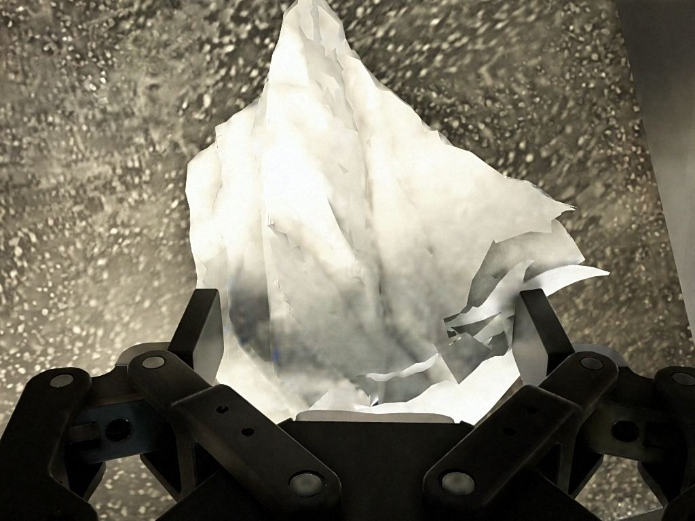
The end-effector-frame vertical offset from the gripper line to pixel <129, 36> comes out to 0.067 m up.
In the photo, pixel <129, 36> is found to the left of the gripper.
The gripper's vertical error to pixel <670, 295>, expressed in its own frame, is 0.024 m down.
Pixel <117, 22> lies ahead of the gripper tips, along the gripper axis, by 0.070 m.
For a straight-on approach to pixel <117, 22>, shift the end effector 0.086 m left and 0.072 m up.
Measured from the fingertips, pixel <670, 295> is 0.126 m away.
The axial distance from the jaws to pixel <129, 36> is 0.068 m.
